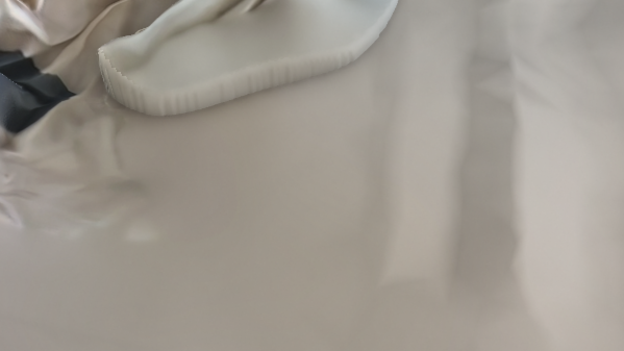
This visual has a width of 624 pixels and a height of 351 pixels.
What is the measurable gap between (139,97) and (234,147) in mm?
93

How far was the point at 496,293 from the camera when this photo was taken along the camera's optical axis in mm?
865

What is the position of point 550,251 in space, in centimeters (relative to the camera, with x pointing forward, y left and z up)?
(88.9, -18.7, -6.0)

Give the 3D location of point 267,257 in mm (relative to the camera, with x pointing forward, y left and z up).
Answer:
(893, 36, -65)

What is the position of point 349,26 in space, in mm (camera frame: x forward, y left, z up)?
(980, -33, 130)

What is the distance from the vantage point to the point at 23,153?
3.088 ft

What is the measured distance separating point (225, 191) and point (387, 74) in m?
0.18

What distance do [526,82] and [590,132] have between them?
6.8 centimetres

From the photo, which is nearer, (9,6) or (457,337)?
(457,337)

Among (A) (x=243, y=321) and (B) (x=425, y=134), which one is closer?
(A) (x=243, y=321)

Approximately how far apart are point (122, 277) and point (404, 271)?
0.22m

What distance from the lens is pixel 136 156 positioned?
0.94m

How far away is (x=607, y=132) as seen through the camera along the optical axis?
96.3cm

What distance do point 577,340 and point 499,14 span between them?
1.035 ft

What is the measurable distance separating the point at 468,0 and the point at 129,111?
32.5 cm

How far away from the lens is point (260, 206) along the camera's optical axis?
0.92 m

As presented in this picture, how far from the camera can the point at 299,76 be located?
38.27 inches

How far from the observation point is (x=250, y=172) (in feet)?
3.06

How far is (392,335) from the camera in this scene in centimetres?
85.6

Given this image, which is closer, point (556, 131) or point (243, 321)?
point (243, 321)

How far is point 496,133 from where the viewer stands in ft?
3.07
